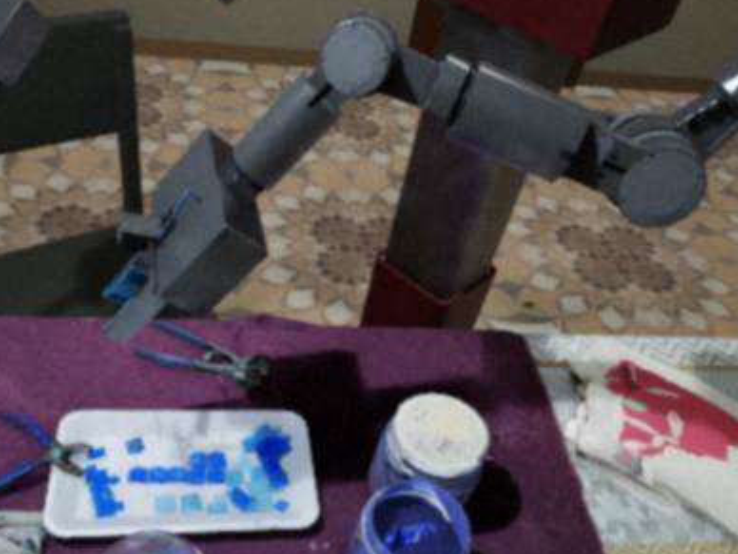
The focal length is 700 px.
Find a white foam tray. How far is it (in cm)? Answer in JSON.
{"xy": [160, 450], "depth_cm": 79.2}
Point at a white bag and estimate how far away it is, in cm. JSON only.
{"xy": [672, 406], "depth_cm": 83.7}
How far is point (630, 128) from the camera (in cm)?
56.3
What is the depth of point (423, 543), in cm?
66.7
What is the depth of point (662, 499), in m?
0.83
